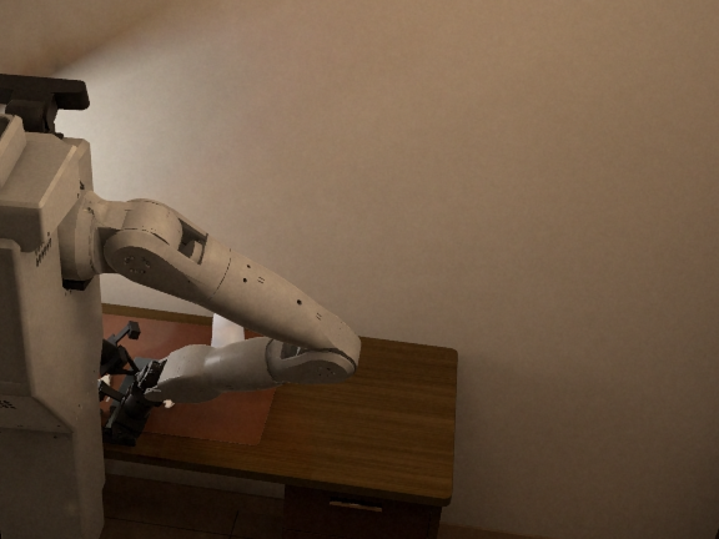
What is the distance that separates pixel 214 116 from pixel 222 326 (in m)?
0.521

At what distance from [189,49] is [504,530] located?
5.648ft

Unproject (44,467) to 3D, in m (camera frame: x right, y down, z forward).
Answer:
(-0.596, 0.374, 1.791)

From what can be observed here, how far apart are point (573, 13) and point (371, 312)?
942 mm

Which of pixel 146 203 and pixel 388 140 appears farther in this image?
pixel 388 140

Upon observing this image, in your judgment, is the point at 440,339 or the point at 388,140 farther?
the point at 440,339

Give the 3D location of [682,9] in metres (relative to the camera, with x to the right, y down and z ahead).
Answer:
(0.708, -0.571, 2.113)

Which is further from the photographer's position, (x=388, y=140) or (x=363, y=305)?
(x=363, y=305)

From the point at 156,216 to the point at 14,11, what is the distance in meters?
1.006

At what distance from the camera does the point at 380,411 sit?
2.342 m

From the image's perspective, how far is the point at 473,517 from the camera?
9.646ft

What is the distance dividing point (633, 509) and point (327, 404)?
109.3 cm

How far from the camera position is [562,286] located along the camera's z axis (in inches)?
98.30

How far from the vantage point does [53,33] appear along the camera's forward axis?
7.541 feet

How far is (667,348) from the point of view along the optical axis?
8.390 feet

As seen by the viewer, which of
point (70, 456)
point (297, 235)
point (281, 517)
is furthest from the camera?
point (281, 517)

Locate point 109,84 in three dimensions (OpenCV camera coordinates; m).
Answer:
(-0.620, -0.459, 2.350)

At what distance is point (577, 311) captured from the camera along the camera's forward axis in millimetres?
2530

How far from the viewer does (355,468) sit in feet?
7.088

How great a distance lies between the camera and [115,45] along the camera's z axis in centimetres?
229.7

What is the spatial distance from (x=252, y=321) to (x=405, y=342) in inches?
38.76

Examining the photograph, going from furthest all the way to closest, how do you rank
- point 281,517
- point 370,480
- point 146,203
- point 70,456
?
point 281,517 → point 370,480 → point 70,456 → point 146,203

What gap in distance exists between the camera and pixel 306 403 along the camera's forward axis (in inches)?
92.28
